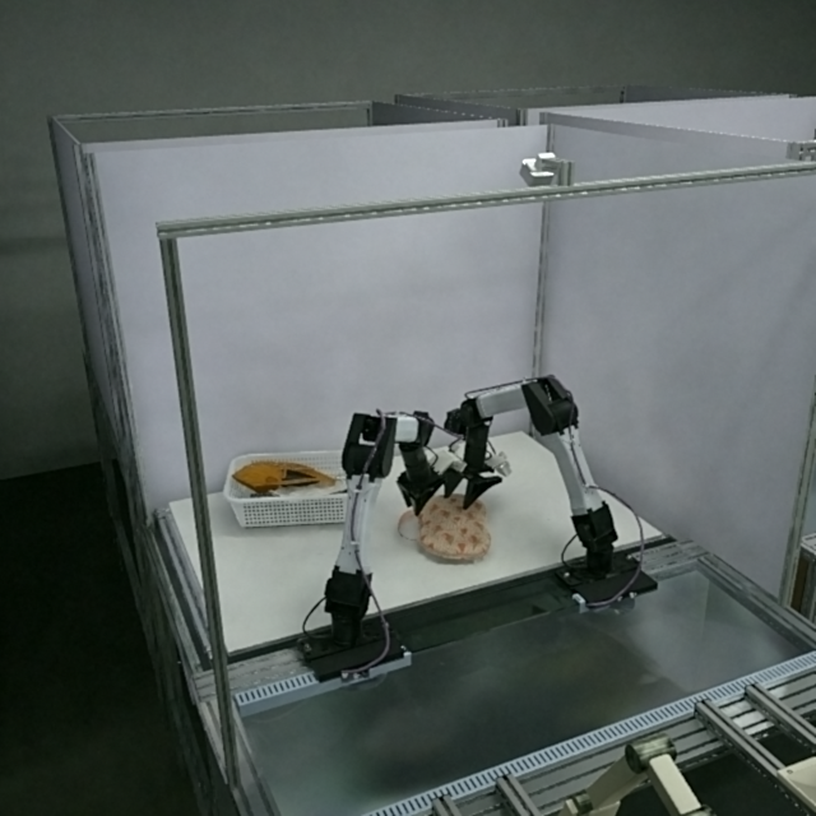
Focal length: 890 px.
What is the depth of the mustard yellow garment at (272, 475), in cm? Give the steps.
True size ≈ 22.7 cm
Endpoints: (234, 480), (317, 470)
Size in pixels = √((317 - 234)² + (480 - 470)²) = 84 px
Distance from the camera = focal length × true size / size in pixels = 890 × 22.7 / 84 = 240.5 cm
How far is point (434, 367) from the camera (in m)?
2.607
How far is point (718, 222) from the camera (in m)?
1.943
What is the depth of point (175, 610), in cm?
205.2
